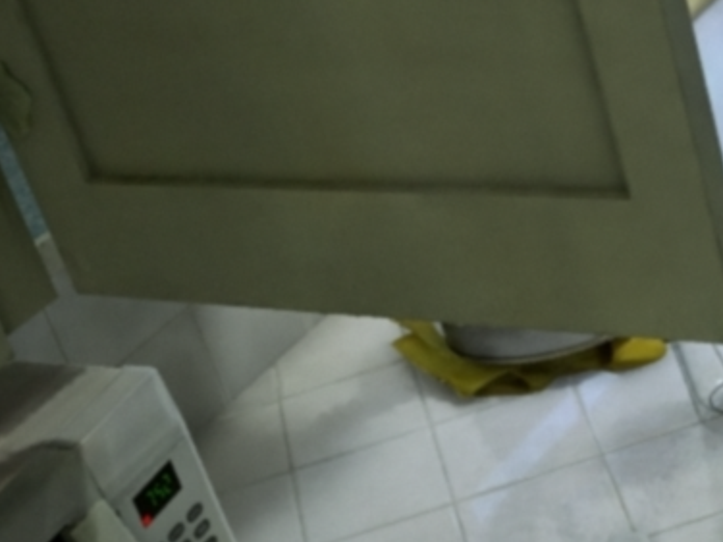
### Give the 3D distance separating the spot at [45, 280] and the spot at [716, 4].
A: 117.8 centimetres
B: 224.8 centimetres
A

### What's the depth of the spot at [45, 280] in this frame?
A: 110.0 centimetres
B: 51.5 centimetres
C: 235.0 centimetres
A

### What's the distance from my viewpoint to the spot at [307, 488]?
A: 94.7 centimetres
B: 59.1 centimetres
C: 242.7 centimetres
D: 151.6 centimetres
D

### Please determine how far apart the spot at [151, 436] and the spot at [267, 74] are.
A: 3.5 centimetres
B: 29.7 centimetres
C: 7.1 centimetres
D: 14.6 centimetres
B

